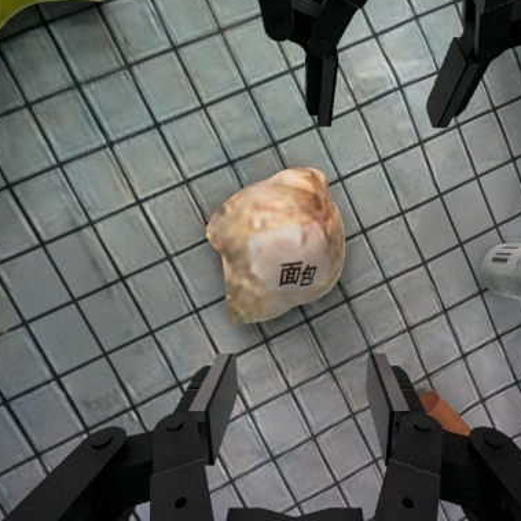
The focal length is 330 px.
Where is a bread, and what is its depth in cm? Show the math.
Location: (263, 276)
Opposite edges: (262, 181), (294, 306)
Span in the image = √((294 - 262)² + (306 - 181)²) = 129 px
Physical span ≈ 9.8 cm
Depth = focal length · physical span / span in the image = 330 · 9.8 / 129 = 25.1 cm
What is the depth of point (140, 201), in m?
0.26
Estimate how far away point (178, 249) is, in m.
0.26
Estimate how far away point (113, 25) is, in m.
0.25
